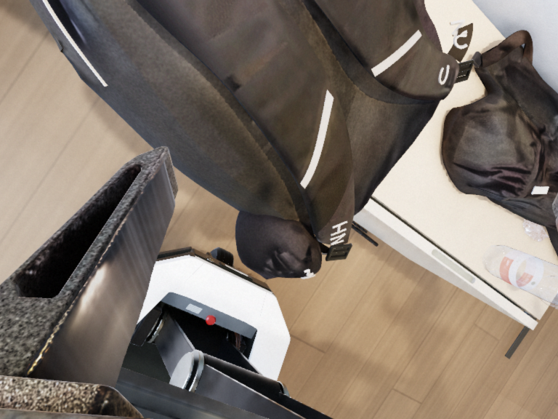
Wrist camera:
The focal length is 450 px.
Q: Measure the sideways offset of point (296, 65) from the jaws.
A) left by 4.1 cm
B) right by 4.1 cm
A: A
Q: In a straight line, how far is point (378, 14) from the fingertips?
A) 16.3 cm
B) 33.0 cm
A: B
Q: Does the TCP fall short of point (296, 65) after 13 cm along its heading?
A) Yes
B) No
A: A
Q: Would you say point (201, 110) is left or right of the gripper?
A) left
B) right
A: A
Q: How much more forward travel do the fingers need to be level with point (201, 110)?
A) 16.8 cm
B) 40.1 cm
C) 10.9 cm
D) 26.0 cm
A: D
